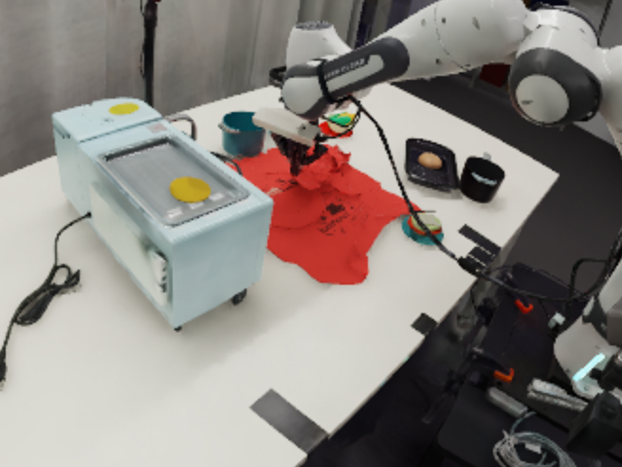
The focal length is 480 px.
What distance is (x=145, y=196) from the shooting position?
682 mm

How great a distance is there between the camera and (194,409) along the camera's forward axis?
0.643 metres

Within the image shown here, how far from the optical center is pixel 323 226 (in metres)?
1.018

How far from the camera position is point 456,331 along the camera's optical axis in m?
1.957

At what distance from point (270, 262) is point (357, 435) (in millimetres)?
883

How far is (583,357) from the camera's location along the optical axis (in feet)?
2.451

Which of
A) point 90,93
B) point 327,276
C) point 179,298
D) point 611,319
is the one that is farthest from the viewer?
point 90,93

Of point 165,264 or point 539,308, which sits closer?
point 165,264

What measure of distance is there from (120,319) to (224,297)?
178 millimetres

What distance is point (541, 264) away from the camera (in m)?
2.449

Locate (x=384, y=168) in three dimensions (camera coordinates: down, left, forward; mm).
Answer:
(-174, -195, 1275)

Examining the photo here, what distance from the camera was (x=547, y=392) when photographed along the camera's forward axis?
2.498 feet

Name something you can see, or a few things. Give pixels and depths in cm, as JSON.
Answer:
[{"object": "black baking tray", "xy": [420, 173], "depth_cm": 128.4}, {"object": "teal pot", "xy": [236, 143], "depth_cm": 115.0}, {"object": "black pot", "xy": [484, 190], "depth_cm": 119.7}, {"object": "light blue toaster oven", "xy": [230, 245], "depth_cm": 70.1}, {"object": "grey griddle tray", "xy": [148, 158], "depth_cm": 76.0}]

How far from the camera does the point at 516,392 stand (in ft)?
2.575

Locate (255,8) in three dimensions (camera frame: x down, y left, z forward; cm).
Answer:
(-73.6, 17.1, 146.1)

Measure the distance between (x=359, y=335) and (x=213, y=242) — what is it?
0.308m

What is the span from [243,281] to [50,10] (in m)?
0.851

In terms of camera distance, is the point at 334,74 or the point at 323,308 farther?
the point at 323,308
